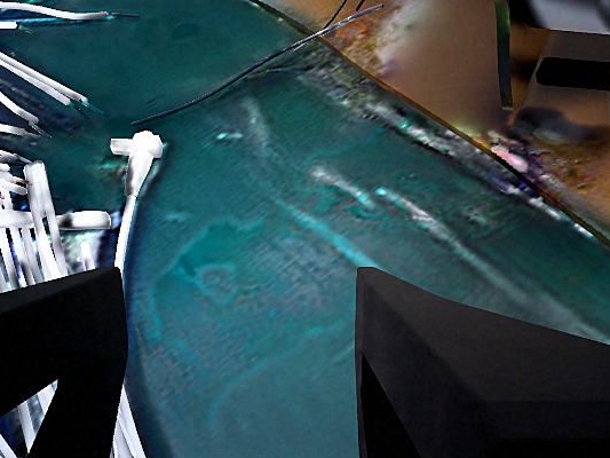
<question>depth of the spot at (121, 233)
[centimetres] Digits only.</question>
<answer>31.6</answer>
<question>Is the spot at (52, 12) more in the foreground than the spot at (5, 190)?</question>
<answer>no</answer>
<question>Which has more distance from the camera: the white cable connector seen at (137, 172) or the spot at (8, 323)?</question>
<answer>white cable connector seen at (137, 172)</answer>
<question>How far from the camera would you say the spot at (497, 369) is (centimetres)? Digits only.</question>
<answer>5.7</answer>
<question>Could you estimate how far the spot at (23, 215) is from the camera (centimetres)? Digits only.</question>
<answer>32.8</answer>
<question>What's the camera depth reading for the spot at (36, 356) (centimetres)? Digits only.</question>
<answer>8.9</answer>
